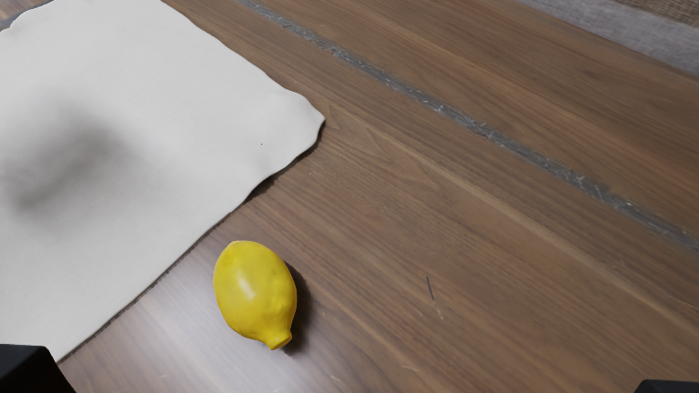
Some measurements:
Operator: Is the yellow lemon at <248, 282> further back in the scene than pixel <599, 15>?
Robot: no
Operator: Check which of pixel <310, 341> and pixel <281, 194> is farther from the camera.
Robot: pixel <281, 194>
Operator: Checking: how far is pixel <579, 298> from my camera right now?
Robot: 30.2cm
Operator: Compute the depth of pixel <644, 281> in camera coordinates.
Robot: 31.0cm
